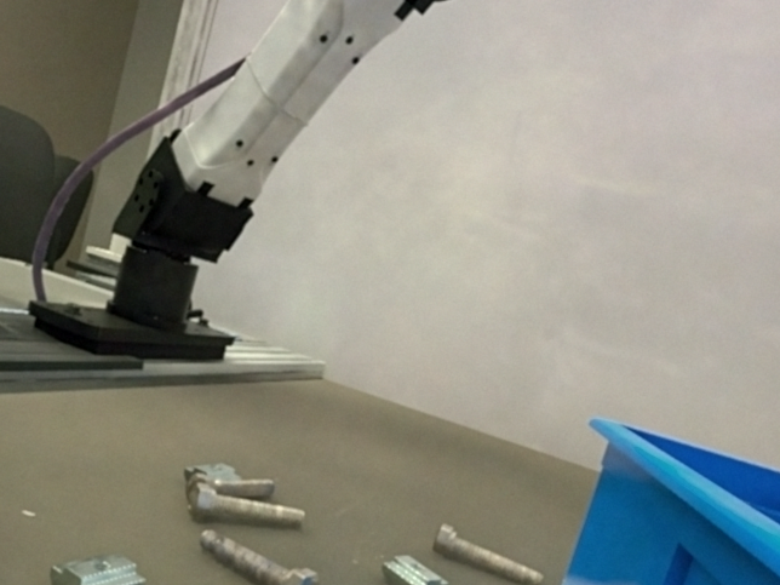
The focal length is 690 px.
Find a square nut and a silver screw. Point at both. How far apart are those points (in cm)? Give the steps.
Square nut: at (403, 575), depth ≈ 26.2 cm
Silver screw: at (196, 508), depth ≈ 27.4 cm
Gap across the image ≈ 8.5 cm
Depth gap = 27.4 - 26.2 = 1.2 cm
Straight-line distance = sqrt(gap across the image^2 + depth gap^2) = sqrt(8.5^2 + 1.2^2) = 8.6 cm
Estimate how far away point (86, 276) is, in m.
1.18
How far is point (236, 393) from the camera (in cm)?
56.4
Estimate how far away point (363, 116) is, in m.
0.86
